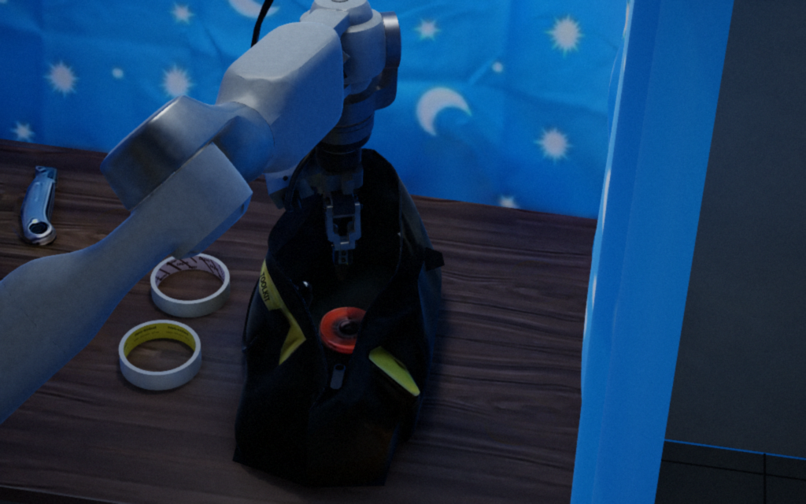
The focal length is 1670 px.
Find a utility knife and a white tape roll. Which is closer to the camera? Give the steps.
Utility knife: at (37, 231), depth ≈ 212.1 cm
White tape roll: at (160, 377), depth ≈ 191.1 cm
Comparison: 191.1 < 212.1
Closer: white tape roll
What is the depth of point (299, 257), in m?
2.100
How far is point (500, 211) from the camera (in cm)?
220.1
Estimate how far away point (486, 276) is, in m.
2.097
